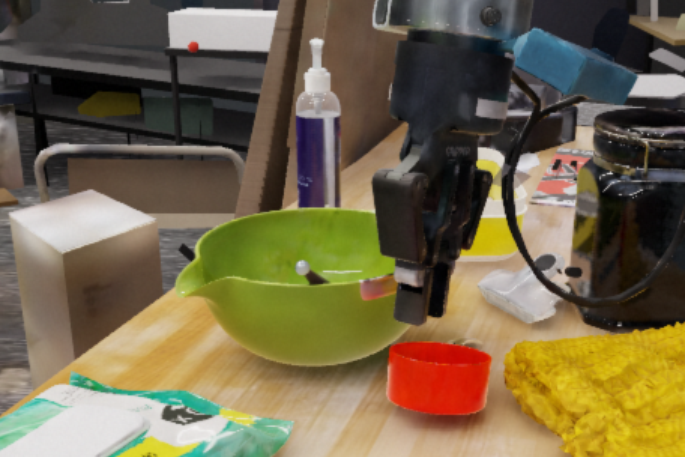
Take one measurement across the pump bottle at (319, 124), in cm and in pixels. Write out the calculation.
Physical span ~ 4.8 cm
Edges: (295, 124), (340, 124)
Span in the image = 340 - 295 = 45 px
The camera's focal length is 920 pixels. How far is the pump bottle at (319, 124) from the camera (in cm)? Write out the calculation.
Distance = focal length * physical span / span in the image = 920 * 4.8 / 45 = 98.1 cm
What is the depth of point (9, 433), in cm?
54.1
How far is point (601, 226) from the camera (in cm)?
77.8
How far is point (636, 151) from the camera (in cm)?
75.6
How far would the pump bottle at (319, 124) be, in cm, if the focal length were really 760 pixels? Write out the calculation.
Distance = focal length * physical span / span in the image = 760 * 4.8 / 45 = 81.1 cm
